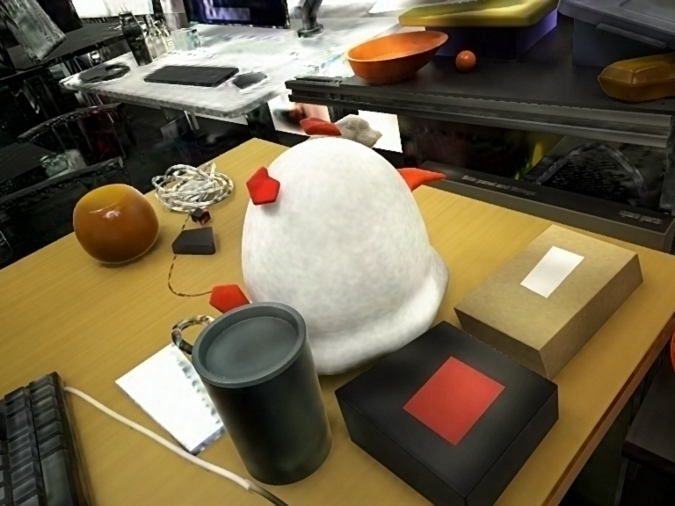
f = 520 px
Does the black box located at (482, 429) sit beyond the 0.2 m mark from the camera?
Answer:
Yes
In the actual world, the orange bowl located at (372, 53) is how far from the surface at (87, 414) (m)?
Answer:
0.810
Of the orange bowl located at (372, 53) and the tan box located at (563, 285), which has the smaller depth?
Answer:
tan box
